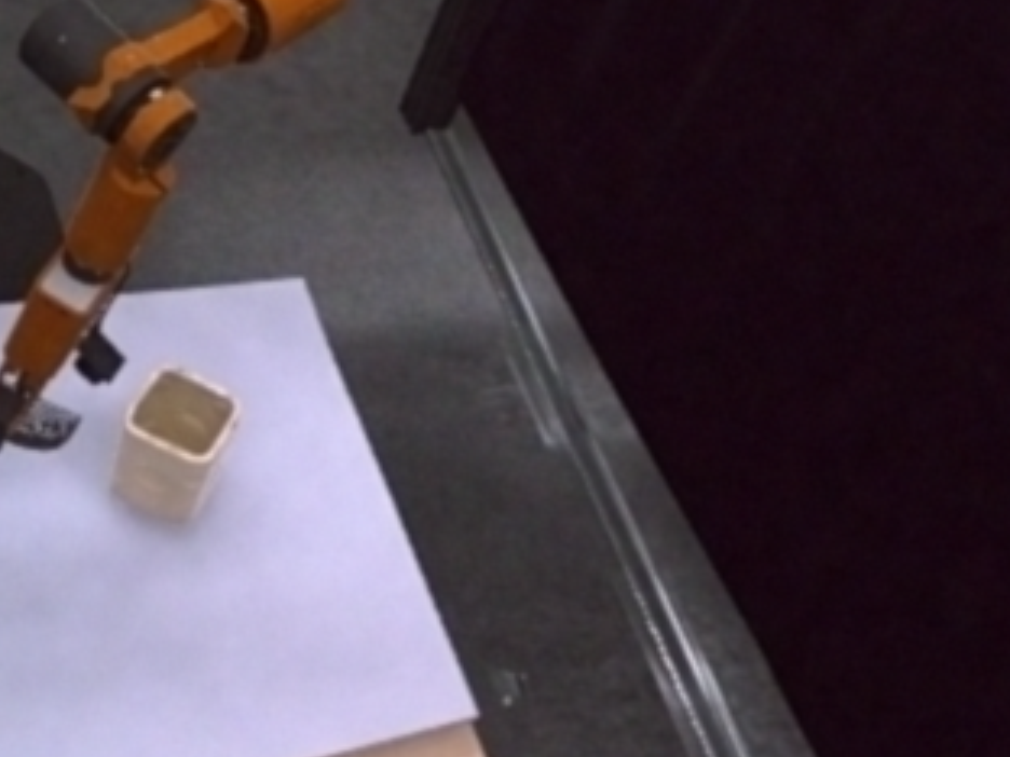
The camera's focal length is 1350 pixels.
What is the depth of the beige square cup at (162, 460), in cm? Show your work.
Actual size ≈ 12.5 cm
Edge pixels: (139, 508), (203, 380)
Size in pixels = √((203 - 139)² + (508 - 380)²) = 143 px
Distance from the camera = focal length · actual size / size in pixels = 1350 · 12.5 / 143 = 118.0 cm
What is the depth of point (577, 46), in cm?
223.4
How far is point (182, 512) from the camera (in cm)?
116.8
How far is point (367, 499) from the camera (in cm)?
127.5
